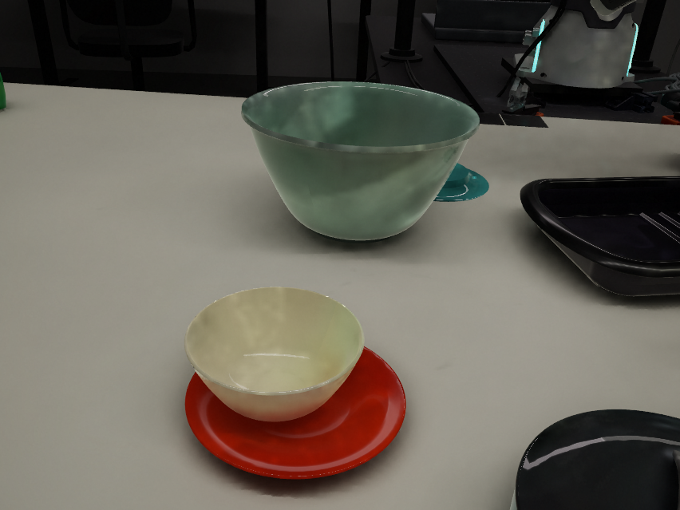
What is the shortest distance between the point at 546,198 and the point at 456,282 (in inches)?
5.53

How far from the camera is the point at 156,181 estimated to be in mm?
529

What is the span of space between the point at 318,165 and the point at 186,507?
0.709 feet

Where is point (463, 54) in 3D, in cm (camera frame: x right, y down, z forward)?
(26.1, -42.4, 129.4)

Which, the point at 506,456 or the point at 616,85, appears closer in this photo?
the point at 506,456

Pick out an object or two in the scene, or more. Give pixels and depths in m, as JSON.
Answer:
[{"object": "green bowl", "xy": [335, 175], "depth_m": 0.379}, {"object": "black baking tray", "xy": [629, 250], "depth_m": 0.447}, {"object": "cream yellow bowl", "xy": [243, 355], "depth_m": 0.301}]

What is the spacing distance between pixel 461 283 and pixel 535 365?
0.285 ft

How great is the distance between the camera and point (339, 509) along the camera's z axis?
238 mm

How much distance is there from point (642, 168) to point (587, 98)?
0.43m

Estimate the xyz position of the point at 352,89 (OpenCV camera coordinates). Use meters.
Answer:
(0.010, -0.137, 0.503)

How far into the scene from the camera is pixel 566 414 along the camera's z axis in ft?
0.96

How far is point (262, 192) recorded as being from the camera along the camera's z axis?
1.697ft

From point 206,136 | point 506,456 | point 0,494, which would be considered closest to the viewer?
point 0,494

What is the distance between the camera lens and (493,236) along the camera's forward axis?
0.46 m

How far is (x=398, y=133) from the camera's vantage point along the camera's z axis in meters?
0.50

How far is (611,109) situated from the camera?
93.5 centimetres

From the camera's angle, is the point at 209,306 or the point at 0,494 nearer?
the point at 0,494

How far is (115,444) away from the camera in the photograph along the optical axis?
262 millimetres
